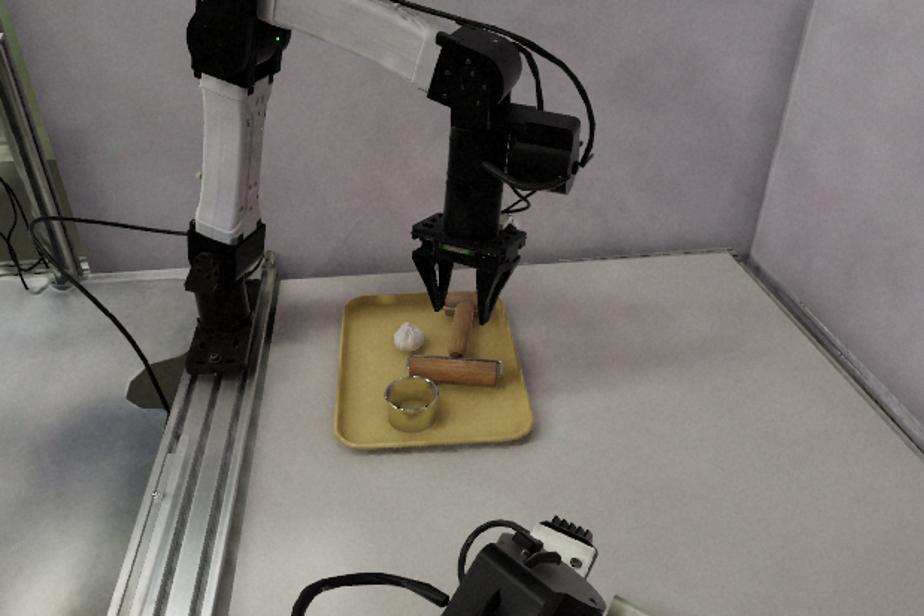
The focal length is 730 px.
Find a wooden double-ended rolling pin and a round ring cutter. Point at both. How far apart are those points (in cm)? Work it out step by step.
Wooden double-ended rolling pin: at (463, 315), depth ≈ 93.7 cm
Round ring cutter: at (429, 396), depth ≈ 83.7 cm
Offset across the image ≈ 10.0 cm
Depth offset = 93.7 - 83.7 = 10.0 cm
Straight-line distance = √(offset across the image² + depth offset²) = √(10.0² + 10.0²) = 14.1 cm
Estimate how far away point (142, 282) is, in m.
1.071
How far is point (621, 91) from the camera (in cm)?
101.9
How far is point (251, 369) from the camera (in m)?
0.887
